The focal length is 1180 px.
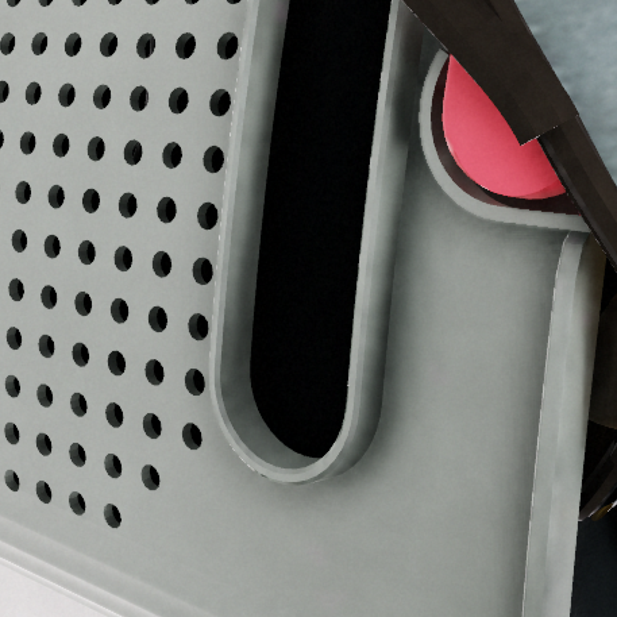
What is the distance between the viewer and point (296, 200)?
0.703 ft

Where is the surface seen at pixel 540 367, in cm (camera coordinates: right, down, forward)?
(3.4, 0.9, 17.8)

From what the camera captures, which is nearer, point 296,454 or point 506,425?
point 506,425

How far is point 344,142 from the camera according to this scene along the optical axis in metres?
0.207

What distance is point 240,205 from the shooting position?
0.204 metres

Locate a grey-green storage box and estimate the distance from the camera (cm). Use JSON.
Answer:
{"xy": [265, 574], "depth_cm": 21.4}

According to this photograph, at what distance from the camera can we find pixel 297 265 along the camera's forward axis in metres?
0.216

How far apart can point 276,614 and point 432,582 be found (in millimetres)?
35

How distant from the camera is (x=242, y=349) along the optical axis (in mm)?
211

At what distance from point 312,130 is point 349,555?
74 millimetres

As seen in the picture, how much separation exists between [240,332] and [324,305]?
0.053ft

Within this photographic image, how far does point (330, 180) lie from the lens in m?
0.209

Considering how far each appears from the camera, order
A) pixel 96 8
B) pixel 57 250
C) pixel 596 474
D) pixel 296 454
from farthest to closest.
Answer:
1. pixel 57 250
2. pixel 96 8
3. pixel 296 454
4. pixel 596 474

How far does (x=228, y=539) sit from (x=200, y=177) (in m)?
0.066

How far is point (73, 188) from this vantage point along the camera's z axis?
0.235 m

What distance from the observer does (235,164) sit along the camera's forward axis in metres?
0.202

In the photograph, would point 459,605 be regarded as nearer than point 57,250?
Yes

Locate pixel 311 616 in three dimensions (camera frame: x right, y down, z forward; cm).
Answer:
(0.0, 5.4, 20.9)
